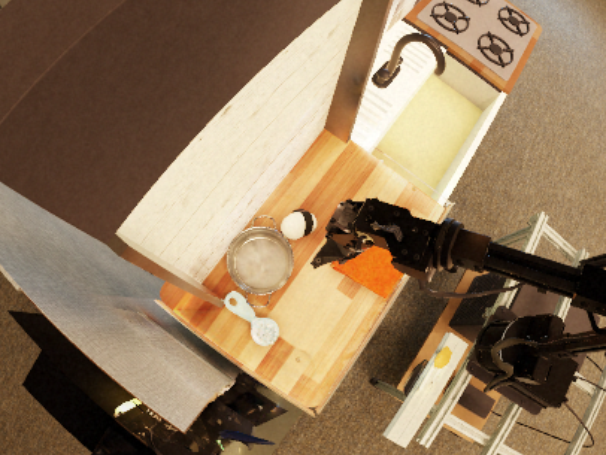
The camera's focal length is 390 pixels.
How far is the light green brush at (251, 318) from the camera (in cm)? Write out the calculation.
Real size ~ 9.4 cm
Opposite edges: (228, 295), (274, 341)
Size in the image = sqrt((274 - 228)**2 + (341 - 295)**2) = 65 px
Distance from the camera = focal length * real size / size in the image = 390 * 9.4 / 65 = 56.4 cm
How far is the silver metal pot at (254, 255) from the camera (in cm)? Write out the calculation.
Real size ~ 9.6 cm
Opposite edges: (233, 280), (289, 243)
Size in the image = sqrt((289 - 233)**2 + (280 - 243)**2) = 67 px
Distance from the camera = focal length * real size / size in the image = 390 * 9.6 / 67 = 55.9 cm
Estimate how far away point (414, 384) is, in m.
0.586
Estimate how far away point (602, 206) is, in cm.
137.8
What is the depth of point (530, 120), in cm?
139.8
